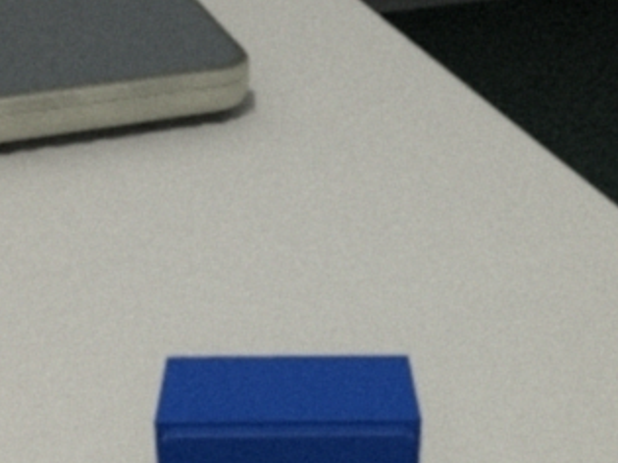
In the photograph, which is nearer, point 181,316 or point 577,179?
point 181,316

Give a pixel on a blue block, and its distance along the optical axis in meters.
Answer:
(289, 458), 0.135 meters

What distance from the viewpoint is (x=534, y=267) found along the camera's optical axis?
25.6 cm

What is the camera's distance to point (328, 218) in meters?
0.274

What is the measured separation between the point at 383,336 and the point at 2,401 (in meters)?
0.074

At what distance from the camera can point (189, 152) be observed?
0.993 feet

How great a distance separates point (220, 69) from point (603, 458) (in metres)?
0.154

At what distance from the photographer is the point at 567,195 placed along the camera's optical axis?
286mm

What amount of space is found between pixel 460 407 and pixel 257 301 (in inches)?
2.04

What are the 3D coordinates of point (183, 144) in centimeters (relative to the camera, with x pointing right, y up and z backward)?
(-3.2, 2.2, -30.6)

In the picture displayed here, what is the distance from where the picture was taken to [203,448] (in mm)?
135

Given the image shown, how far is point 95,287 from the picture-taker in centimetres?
24.6

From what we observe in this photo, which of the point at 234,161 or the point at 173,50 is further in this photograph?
the point at 173,50

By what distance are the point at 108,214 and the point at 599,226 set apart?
0.373ft

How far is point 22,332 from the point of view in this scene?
232 mm

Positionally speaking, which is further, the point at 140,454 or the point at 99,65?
the point at 99,65

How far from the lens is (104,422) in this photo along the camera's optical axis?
0.208 metres

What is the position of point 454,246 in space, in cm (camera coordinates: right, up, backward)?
(3.3, -0.3, -26.4)
